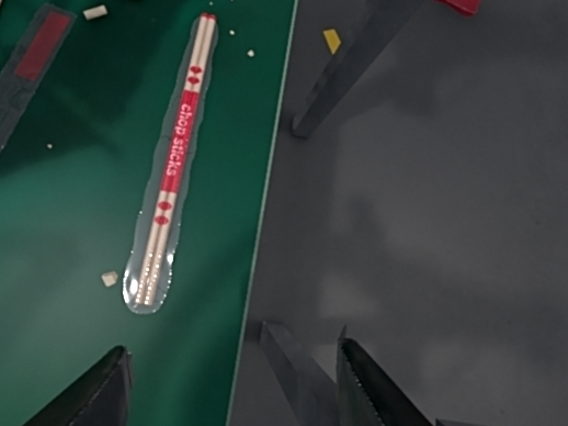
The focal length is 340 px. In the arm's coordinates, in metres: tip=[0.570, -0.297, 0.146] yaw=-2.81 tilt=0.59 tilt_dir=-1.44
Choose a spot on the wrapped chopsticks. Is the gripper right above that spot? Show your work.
Wrapped chopsticks: at (173, 182)
Spot straight below the gripper: (223, 301)
Error right in the image ≈ -0.029 m
Error up in the image ≈ 0.064 m
Image right, in the arm's axes = (cos(yaw), sin(yaw)) = (cos(-2.81), sin(-2.81)) = (-0.946, -0.326)
Image up, in the arm's axes = (-sin(yaw), cos(yaw)) = (0.326, -0.946)
Move = error right × image right + error up × image up = -0.029 × (-0.946, -0.326) + 0.064 × (0.326, -0.946) = (0.048, -0.051) m
New position = tip + move = (0.570, -0.297) + (0.048, -0.051) = (0.618, -0.348) m
Distance to move = √(0.048² + (-0.051)²) = 0.070 m
Lined up (within 0.02 m)? 0.070 ≥ 0.02, so no
